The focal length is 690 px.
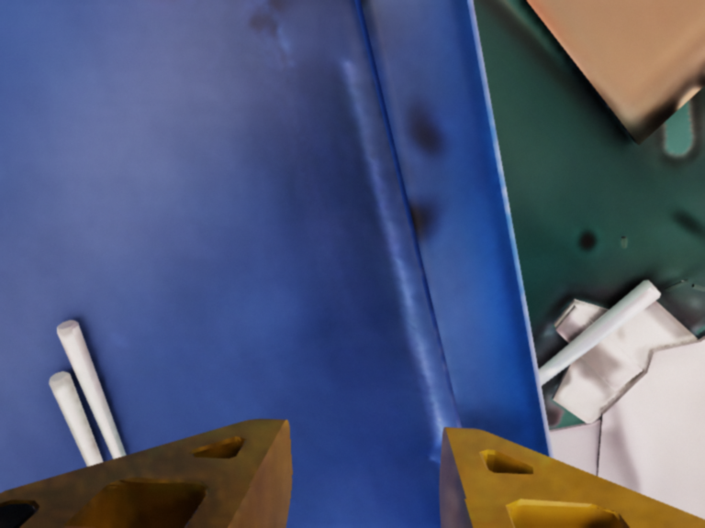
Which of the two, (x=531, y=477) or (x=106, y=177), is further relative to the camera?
(x=106, y=177)

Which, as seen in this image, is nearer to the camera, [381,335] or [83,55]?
[83,55]

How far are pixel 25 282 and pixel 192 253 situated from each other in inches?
1.79

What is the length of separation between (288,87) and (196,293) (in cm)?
5.9

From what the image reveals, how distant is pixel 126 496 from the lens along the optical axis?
7.5 centimetres

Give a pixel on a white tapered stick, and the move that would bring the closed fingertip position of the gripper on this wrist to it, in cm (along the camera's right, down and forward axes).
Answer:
[74, 407], offset (-7.8, 1.4, 9.5)

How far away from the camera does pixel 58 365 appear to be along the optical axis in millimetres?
191

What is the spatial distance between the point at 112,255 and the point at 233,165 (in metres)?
0.041

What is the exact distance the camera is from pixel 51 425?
199mm

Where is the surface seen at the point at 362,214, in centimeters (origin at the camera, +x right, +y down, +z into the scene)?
(0.2, -1.2, 17.2)

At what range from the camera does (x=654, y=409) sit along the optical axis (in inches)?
7.80

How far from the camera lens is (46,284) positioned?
0.594ft

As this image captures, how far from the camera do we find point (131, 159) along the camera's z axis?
0.167m

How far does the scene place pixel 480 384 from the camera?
0.337 feet

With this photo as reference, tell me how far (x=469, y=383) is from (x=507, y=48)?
9.3 cm

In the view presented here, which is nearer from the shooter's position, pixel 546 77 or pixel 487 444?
pixel 487 444

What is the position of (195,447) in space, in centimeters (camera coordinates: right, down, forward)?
(-1.9, 2.2, 8.3)

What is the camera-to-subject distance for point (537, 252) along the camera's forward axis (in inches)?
7.24
